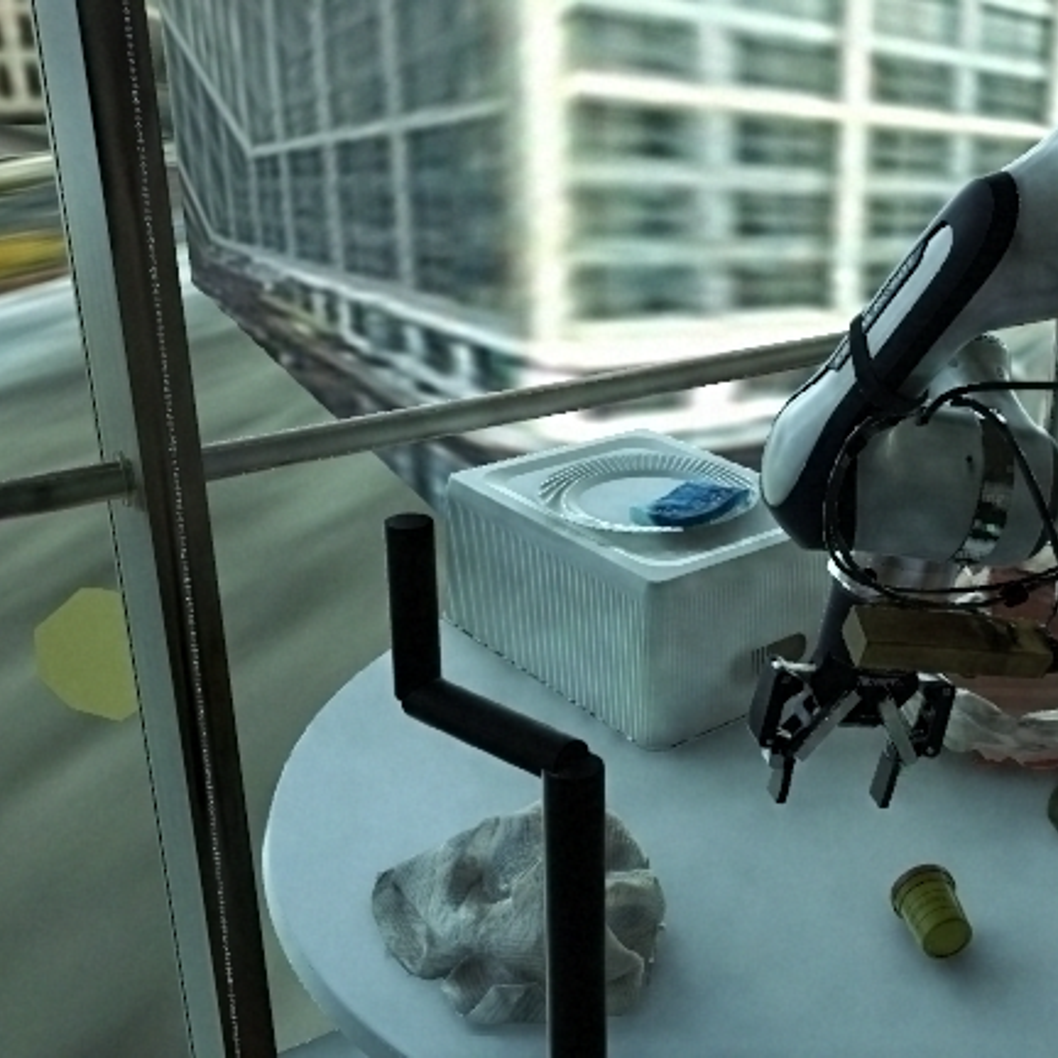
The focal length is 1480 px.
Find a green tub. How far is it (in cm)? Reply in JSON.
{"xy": [931, 897], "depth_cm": 108.1}
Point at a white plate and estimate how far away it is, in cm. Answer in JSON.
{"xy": [642, 476], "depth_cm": 155.5}
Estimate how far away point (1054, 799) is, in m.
1.267
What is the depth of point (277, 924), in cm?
112.3
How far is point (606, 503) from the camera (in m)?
1.482
